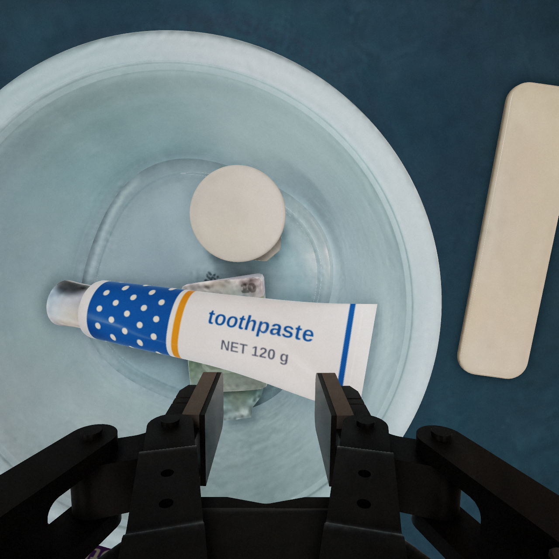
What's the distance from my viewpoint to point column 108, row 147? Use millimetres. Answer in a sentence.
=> In this image, the depth of point column 108, row 147 is roughly 245 mm.
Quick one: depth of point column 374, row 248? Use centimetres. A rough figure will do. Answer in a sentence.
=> The estimated depth of point column 374, row 248 from the camera is 23 cm.
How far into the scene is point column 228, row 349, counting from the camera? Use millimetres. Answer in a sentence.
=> Point column 228, row 349 is at a depth of 229 mm.
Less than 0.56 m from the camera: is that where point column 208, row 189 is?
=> yes
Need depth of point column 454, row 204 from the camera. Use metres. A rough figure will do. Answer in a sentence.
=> Measured from the camera, point column 454, row 204 is 0.28 m away.
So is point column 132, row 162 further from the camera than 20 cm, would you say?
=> yes
